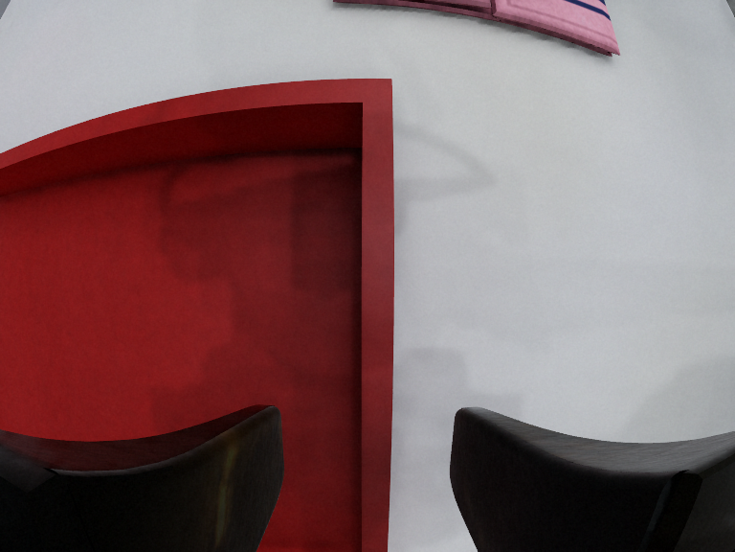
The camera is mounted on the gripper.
Lining the jaws up with point column 466, row 3 requires a translation of 1.7 in to the right and 6.3 in up.
To aim the arm at point column 318, row 303, jog it 0.7 in to the left and 1.3 in up.
In the gripper's forward direction, the gap from the tips to point column 466, row 3 measures 1.3 in.
